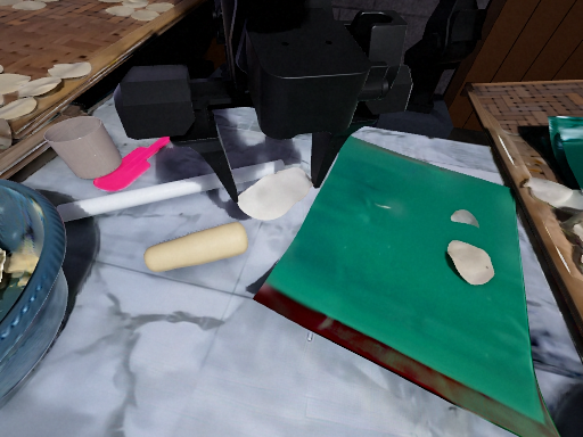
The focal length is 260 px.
* **d(the white rolling pin at (150, 197), the pink spatula at (125, 172)):** 8 cm
* **farther object (the green mat at (410, 307) | the dough disc at (144, 14)):** the dough disc
* **depth diff the woven tray at (59, 24) - the pink spatula at (125, 172):** 14 cm
* **viewer distance to the white rolling pin at (150, 197):** 32 cm
